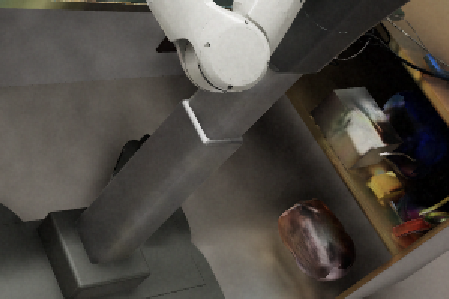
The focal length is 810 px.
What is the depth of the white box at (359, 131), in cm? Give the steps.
Physical size ≈ 26.3 cm
Opposite edges: (332, 90), (379, 162)
Apparent size = √((379 - 332)² + (162 - 90)²) = 86 px
Distance = focal length · physical size / apparent size = 810 · 26.3 / 86 = 247.7 cm
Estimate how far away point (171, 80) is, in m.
2.753
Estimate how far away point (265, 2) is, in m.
1.125
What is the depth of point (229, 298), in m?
2.281
